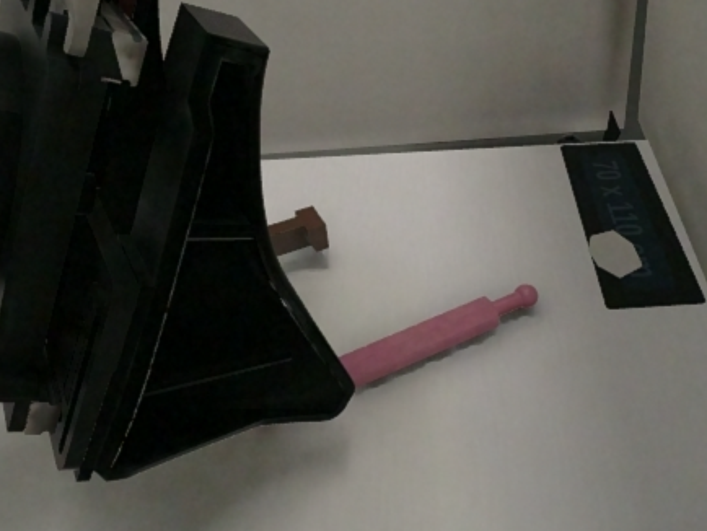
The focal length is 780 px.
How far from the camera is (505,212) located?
0.348 meters

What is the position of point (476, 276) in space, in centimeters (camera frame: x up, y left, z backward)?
(-0.4, -4.9, -31.5)

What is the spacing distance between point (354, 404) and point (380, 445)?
0.020 m

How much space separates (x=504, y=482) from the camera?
9.35 inches

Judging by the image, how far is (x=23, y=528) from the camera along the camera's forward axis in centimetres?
23.8

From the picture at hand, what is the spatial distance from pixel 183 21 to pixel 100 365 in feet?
0.226

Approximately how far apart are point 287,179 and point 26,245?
24.6cm

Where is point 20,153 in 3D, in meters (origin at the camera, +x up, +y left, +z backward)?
(0.022, 0.065, -0.148)

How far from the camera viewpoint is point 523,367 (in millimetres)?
274

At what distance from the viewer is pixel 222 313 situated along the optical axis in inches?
7.27

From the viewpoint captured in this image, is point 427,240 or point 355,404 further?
point 427,240

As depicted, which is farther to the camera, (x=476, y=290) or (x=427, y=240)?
(x=427, y=240)

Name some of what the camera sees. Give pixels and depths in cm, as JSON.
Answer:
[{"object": "pink rod", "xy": [406, 351], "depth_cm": 27.1}]

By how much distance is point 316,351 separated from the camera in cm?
20.4

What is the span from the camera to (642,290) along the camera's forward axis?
29.9cm

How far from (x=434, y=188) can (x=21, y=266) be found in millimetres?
246

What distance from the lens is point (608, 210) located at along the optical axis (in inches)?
13.41

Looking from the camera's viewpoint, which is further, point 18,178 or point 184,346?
point 184,346
